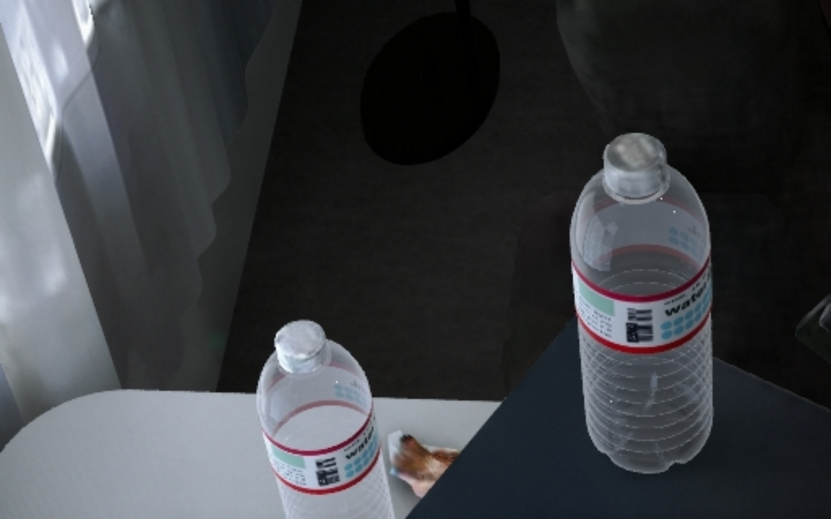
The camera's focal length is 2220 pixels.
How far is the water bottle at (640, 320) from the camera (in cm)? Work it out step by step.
Physical size ≈ 6.1 cm
Opposite edges: (577, 323), (710, 317)
Size in the image = √((710 − 577)² + (323 − 317)²) = 133 px
Depth = focal length × physical size ÷ size in the image = 2220 × 6.1 ÷ 133 = 101.8 cm
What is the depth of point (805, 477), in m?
1.083
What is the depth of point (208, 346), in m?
2.376
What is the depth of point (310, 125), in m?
2.675
